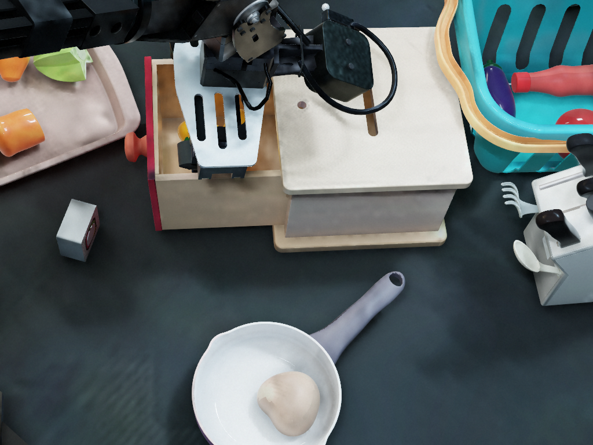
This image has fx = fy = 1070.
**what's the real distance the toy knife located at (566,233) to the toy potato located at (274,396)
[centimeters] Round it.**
25 centimetres

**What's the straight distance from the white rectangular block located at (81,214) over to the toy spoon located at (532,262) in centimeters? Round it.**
36 centimetres

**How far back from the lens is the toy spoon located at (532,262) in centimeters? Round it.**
84 centimetres

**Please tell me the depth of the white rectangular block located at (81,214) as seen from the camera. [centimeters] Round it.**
86 centimetres

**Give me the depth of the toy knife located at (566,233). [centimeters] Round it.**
78 centimetres

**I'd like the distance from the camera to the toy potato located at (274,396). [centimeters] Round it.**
81 centimetres

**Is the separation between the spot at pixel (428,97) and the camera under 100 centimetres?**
yes

